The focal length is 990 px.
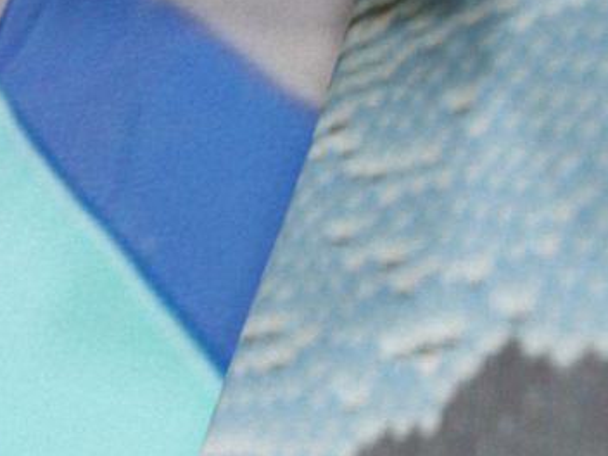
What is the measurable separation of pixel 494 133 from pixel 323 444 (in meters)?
0.05

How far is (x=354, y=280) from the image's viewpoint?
0.496 feet

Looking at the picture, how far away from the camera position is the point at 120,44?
224 mm

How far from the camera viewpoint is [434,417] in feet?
0.44

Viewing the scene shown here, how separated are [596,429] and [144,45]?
0.14 meters

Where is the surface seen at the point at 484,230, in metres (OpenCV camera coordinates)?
(0.025, 0.000, 0.138)

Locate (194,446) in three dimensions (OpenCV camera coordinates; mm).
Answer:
(-16, 33, 161)

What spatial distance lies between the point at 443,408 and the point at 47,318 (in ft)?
0.30

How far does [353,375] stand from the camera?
145mm

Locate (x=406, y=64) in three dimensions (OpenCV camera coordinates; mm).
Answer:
(17, -27, 161)

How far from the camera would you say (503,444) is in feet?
0.40

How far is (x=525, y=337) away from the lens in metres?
0.13

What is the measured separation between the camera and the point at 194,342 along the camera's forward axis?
0.561 feet

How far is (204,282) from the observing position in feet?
0.58

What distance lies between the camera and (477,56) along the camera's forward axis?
14.9 centimetres
